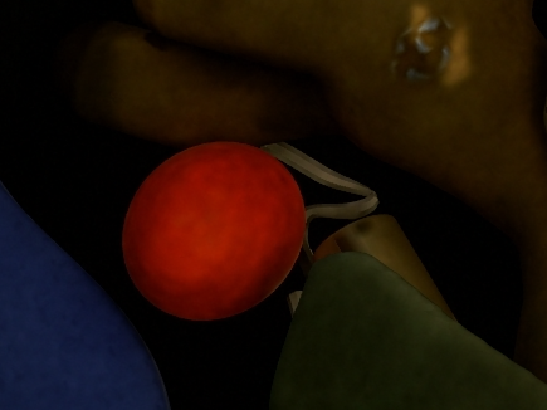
**I want to know how far the red ball seen at [234, 216] is from the camera. Measure in cm.**
52.9 centimeters

**Checking: how far is point [201, 365] from the red ball seen at [234, 216] in cm?**
5.2 centimeters

**What depth does the camera see point [146, 278] at in cm?**
54.0 centimeters

**Camera distance of point [201, 365] in cm?**
56.4 centimeters

**Give me the range from the camera to point [361, 120]. Measure in cm.**
54.9 centimeters

**How far off is point [142, 242] from whoever took this picture in cm?**
53.3 centimeters

